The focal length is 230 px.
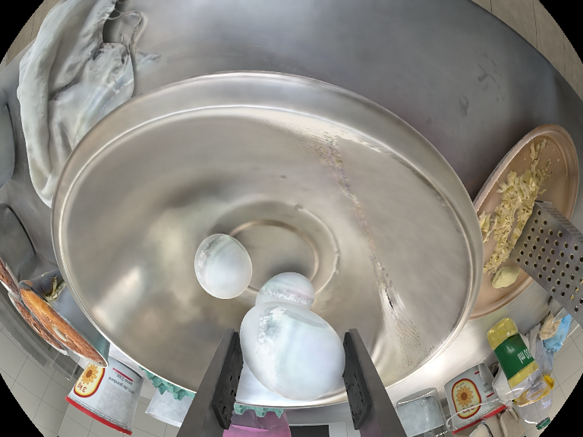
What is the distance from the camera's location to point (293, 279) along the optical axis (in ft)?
0.581

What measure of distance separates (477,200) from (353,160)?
5.38 inches

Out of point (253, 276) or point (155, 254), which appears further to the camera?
point (253, 276)

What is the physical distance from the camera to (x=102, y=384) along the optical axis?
0.985 feet

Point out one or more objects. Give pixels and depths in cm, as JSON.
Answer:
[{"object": "white egg", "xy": [300, 363], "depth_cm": 7.5}, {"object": "margarine bucket", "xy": [108, 396], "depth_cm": 28.8}, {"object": "silver metal box grater", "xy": [545, 210], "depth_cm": 14.0}, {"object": "oil bottle", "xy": [510, 353], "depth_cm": 22.7}, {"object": "round beige plate", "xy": [491, 196], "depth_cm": 15.9}]

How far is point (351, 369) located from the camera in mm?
81

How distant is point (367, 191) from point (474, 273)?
77 millimetres

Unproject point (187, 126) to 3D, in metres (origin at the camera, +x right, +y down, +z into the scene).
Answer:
(-0.038, -0.033, 0.072)

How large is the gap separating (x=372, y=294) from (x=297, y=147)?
0.152 meters

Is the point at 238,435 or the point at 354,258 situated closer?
the point at 354,258

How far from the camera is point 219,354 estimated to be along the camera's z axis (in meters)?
0.081

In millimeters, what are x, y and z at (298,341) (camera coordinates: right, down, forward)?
(3, 48, 81)

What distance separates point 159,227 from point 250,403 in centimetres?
19.8

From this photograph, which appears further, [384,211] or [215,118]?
[384,211]

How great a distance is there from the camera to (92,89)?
0.350 ft

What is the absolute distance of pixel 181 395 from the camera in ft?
1.146

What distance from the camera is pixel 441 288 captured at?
0.122 meters

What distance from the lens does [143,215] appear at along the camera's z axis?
5.46 inches
